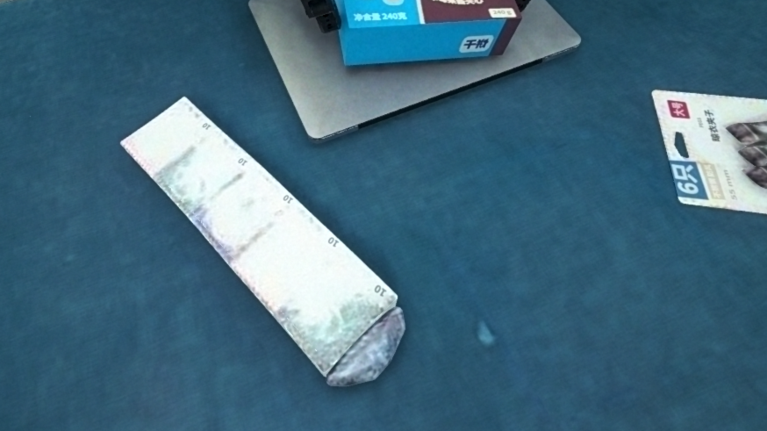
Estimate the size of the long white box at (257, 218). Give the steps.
Physical size ≈ 30.0 cm
Endpoints: (164, 110), (386, 366)
Apparent size = √((386 - 164)² + (366 - 110)²) = 339 px
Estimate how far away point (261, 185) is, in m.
0.399
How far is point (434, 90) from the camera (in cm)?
45.3
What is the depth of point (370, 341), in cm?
33.3
